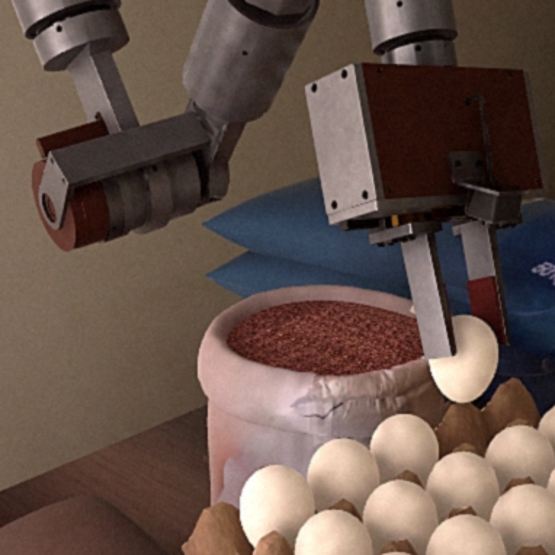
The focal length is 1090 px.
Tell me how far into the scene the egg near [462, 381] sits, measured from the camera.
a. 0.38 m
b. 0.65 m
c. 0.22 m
b
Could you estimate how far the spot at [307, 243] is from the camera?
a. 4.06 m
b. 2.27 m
b
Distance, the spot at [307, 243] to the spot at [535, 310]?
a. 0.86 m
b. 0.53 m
b
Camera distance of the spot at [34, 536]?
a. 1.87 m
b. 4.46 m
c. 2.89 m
a
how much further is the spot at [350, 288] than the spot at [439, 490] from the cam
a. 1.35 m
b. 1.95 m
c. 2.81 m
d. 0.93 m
a
